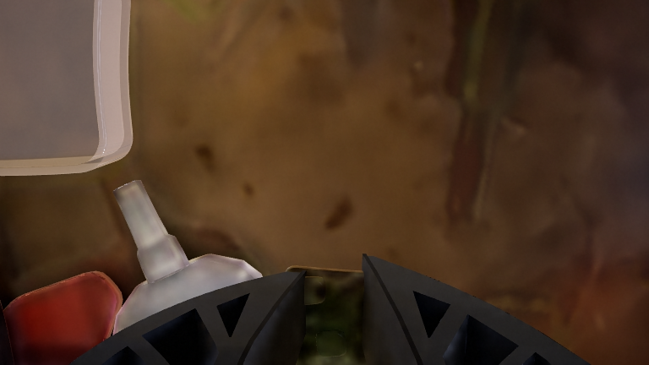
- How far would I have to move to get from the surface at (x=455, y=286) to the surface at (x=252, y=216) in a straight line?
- 61 millimetres
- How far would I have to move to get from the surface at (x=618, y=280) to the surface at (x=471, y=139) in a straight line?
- 55 millimetres
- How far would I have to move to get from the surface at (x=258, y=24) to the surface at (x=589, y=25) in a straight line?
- 91 millimetres
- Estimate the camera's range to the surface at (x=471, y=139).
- 205 millimetres
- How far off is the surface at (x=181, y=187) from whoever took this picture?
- 217 millimetres
